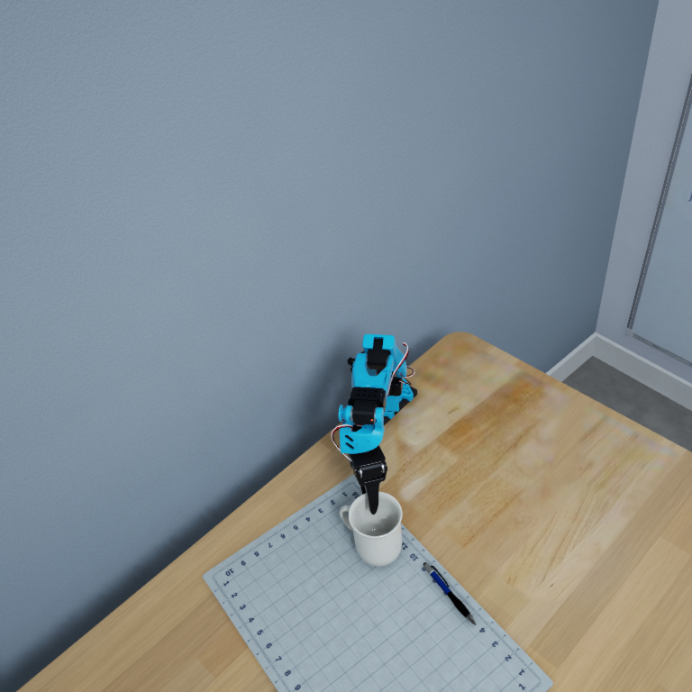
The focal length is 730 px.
[request] How far does the point at (574, 46) lie from the point of view of this shot?
[reply] I'd say 1.55 m.
[request] Let me check the distance from the white mug @ (385, 547) to the pen @ (448, 592).
[reply] 0.11 m
[request] the depth at the white mug @ (385, 547)?
[reply] I'd say 1.10 m.
[request] Next: the pen @ (448, 592) or the point at (533, 132), which is closer to the camera?
[reply] The pen @ (448, 592), it seems.
